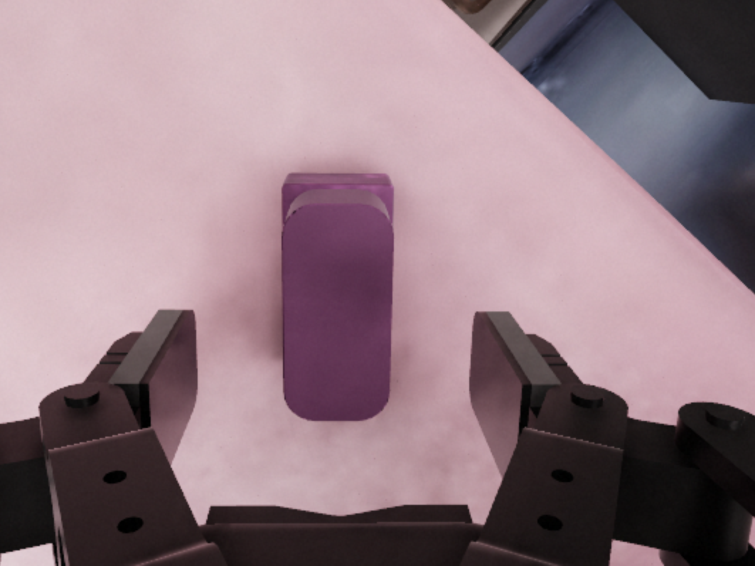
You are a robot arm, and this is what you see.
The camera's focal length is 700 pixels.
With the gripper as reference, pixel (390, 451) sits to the right.
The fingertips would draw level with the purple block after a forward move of thirty-one millimetres.
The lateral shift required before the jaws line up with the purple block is four millimetres to the right.
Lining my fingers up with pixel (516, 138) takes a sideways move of fifty-five millimetres to the right.
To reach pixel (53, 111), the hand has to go left.
